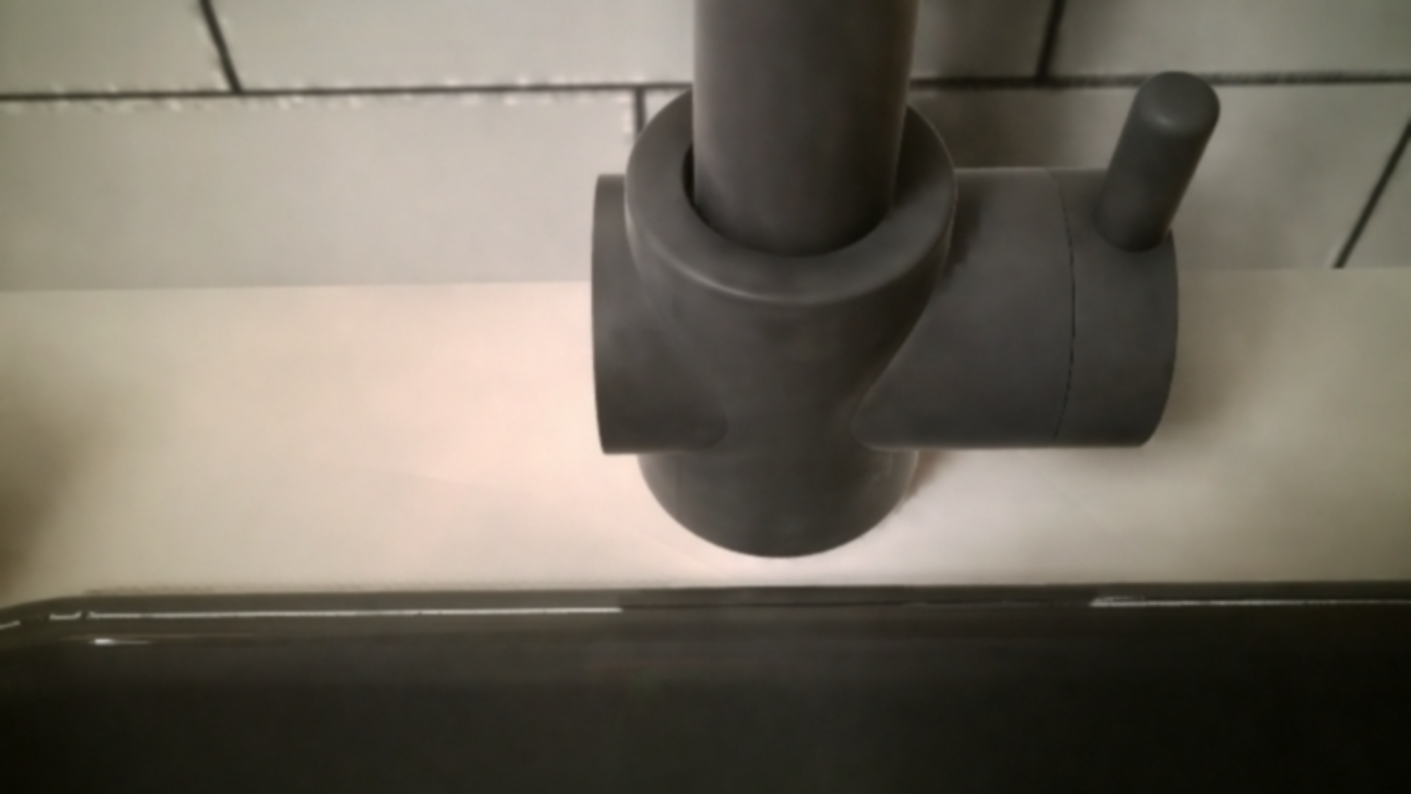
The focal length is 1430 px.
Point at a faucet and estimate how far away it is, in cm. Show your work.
Pixel: (869, 353)
Edges: (592, 323), (1072, 323)
Size in pixels = 1072 - 592 = 480 px
Actual size ≈ 5.0 cm
Depth = focal length × actual size / size in pixels = 1430 × 5.0 / 480 = 14.9 cm
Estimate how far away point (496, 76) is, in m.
0.17
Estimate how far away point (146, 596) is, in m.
0.17
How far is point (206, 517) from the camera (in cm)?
18.1
